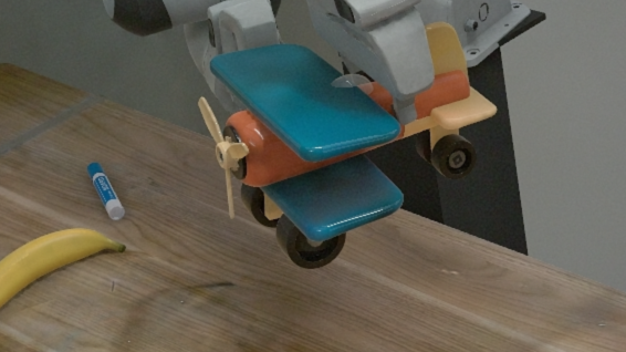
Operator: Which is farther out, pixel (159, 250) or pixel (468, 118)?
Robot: pixel (159, 250)
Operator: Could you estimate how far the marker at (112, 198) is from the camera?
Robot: 2.18 metres
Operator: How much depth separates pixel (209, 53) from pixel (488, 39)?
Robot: 0.38 metres
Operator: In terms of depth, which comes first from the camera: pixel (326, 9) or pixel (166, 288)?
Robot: pixel (326, 9)
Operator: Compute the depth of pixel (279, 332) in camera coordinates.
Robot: 1.91 metres
